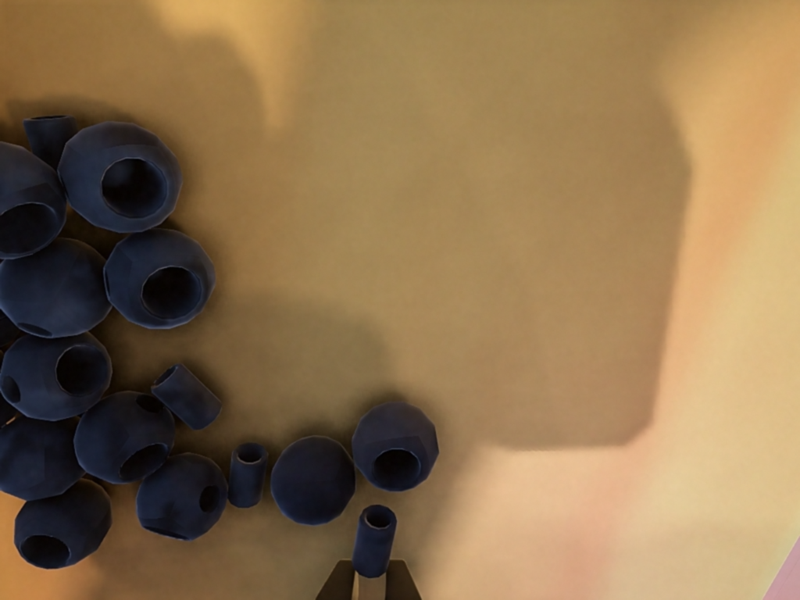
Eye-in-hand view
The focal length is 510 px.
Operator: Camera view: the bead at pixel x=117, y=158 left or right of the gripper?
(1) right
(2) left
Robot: (2)
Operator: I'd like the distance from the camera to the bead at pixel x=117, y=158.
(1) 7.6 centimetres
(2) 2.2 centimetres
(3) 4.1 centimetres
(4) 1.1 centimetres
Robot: (1)
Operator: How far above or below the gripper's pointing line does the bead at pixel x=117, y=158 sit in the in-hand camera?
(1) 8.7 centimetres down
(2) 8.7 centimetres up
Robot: (2)
